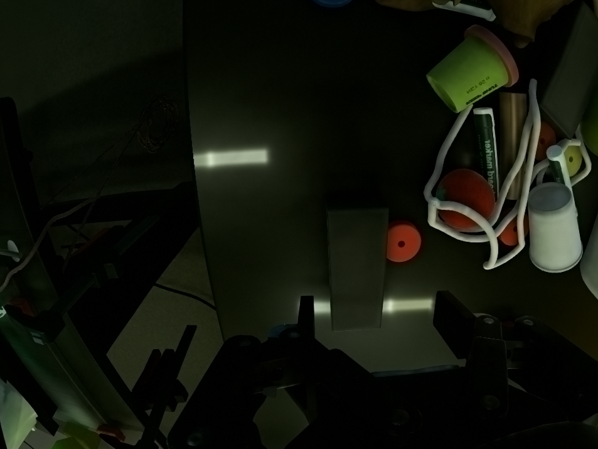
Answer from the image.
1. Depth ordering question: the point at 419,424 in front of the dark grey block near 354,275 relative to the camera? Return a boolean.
True
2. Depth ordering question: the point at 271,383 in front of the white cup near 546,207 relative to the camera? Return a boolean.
True
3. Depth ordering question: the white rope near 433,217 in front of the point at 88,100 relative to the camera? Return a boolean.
True
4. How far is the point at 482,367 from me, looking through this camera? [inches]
Its depth is about 2.8 in.
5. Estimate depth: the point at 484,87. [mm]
166 mm from the camera.
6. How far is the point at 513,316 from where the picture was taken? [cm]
Roughly 29.0 cm.
